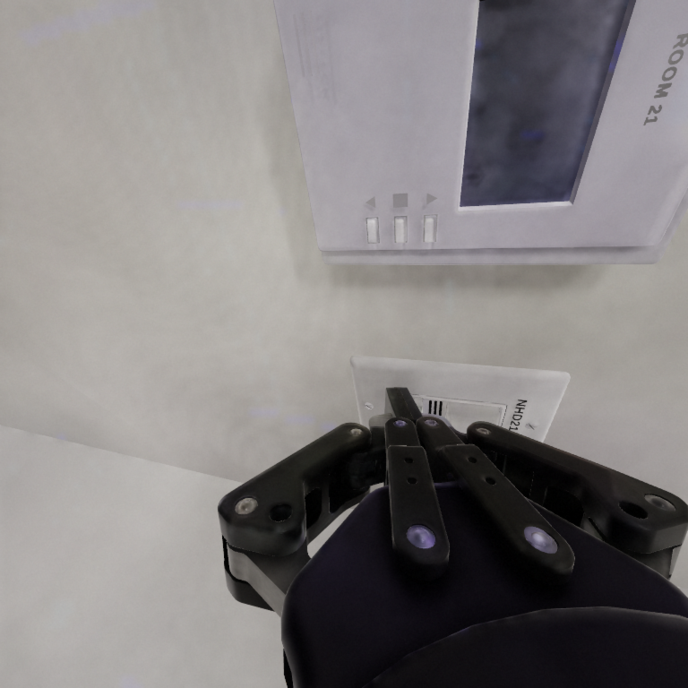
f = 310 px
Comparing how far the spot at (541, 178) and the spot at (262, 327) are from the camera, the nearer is the spot at (541, 178).
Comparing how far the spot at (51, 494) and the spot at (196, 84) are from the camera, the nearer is the spot at (196, 84).
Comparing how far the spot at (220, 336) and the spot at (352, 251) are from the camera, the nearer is the spot at (352, 251).
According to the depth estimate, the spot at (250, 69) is 115 mm from the camera.
